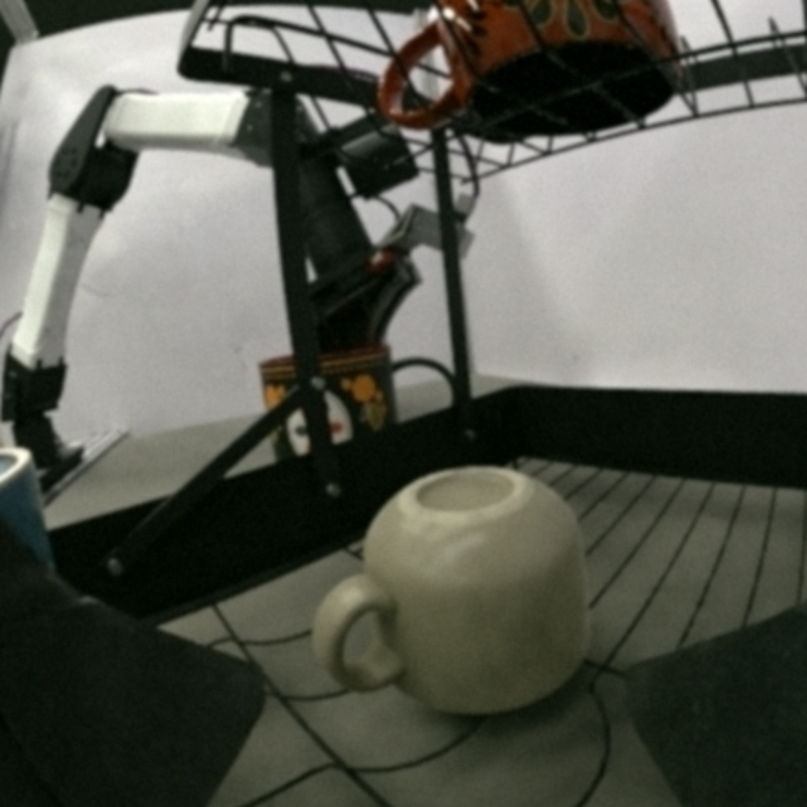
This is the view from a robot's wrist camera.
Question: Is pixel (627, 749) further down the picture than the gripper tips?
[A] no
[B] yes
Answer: B

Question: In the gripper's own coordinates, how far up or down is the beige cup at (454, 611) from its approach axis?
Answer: Up by 1.5 cm

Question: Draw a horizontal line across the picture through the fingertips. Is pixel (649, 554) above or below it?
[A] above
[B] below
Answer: A

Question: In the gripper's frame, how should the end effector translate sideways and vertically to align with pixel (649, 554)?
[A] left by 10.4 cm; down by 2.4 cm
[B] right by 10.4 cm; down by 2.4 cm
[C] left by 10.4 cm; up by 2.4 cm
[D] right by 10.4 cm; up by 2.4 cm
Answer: B

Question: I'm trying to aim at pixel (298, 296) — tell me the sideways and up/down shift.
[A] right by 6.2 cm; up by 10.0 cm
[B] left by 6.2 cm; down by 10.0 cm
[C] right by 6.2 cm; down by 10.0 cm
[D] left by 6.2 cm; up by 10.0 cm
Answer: D

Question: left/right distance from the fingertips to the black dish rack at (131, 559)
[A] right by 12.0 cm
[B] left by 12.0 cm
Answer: B

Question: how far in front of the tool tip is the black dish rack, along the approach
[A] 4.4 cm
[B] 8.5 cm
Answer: A

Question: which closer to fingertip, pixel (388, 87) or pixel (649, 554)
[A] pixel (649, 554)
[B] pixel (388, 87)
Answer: A

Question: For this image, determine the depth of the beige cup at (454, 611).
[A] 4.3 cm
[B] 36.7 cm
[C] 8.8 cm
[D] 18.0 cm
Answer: C

